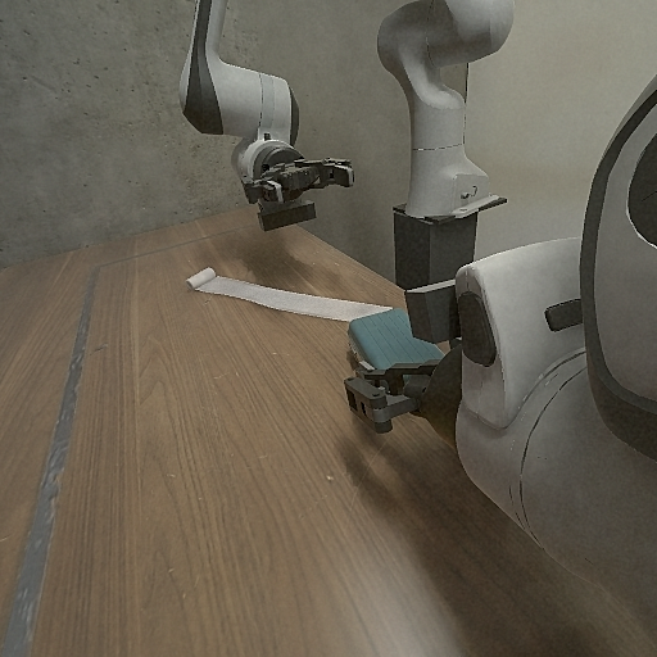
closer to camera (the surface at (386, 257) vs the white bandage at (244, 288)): The white bandage at (244, 288).
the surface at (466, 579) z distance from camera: 22 cm.
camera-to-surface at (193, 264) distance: 77 cm.
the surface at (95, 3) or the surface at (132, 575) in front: The surface at (132, 575).
